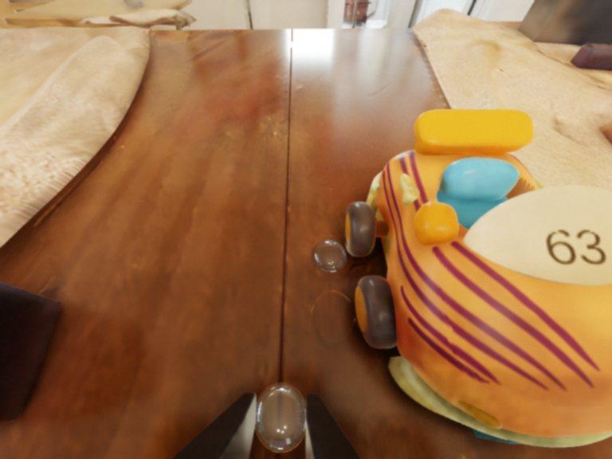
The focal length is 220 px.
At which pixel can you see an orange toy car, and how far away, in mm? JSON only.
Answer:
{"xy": [504, 316], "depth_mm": 54}

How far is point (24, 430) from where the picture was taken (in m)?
0.083

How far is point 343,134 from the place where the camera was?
0.647 ft

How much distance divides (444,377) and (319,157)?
15.7 centimetres

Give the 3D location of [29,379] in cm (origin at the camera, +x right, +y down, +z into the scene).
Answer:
(-11.5, 6.2, 9.0)

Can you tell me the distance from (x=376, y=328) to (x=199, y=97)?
27.8cm

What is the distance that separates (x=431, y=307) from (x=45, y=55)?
519 mm

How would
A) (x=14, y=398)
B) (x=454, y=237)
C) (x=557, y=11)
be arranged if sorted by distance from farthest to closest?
(x=557, y=11), (x=14, y=398), (x=454, y=237)

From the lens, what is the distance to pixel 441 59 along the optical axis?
0.945 feet

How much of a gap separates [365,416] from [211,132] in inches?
8.88

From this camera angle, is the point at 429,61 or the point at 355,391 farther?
the point at 429,61

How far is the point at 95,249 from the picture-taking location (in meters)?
0.129

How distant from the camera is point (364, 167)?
0.560 ft

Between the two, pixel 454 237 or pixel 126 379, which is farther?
pixel 126 379

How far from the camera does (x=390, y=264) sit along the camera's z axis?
9.3cm

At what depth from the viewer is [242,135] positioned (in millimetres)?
196

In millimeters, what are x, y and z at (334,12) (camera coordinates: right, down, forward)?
(166, -1275, 1279)

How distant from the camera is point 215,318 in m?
0.107
